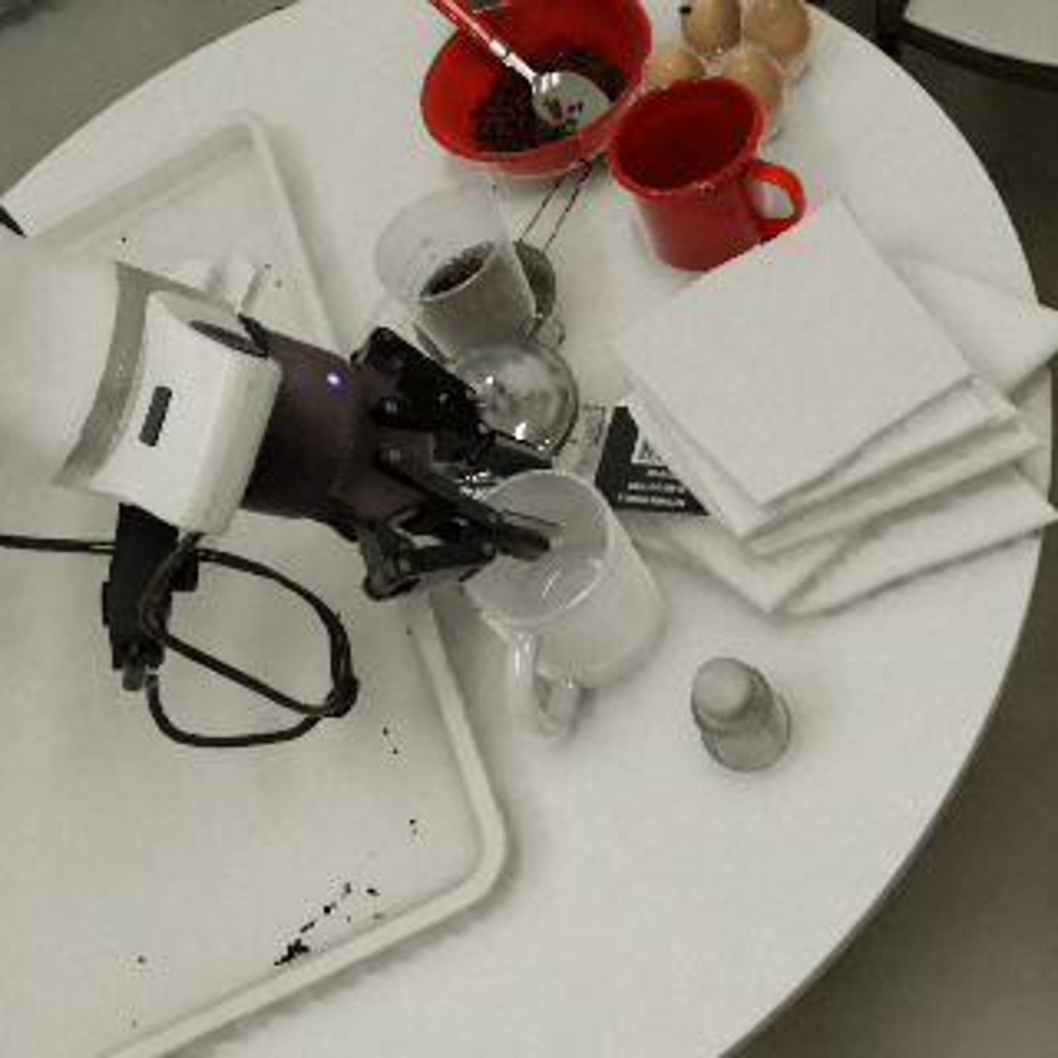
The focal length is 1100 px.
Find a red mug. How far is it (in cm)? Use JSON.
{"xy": [719, 200], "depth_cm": 62.8}
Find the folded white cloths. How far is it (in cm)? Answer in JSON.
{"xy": [854, 335], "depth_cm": 54.4}
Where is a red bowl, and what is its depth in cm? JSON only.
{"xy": [629, 21], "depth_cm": 73.9}
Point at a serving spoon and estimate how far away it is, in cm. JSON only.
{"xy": [457, 14], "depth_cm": 76.7}
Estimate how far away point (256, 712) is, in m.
0.637
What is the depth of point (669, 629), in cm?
58.6
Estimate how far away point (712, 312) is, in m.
0.590
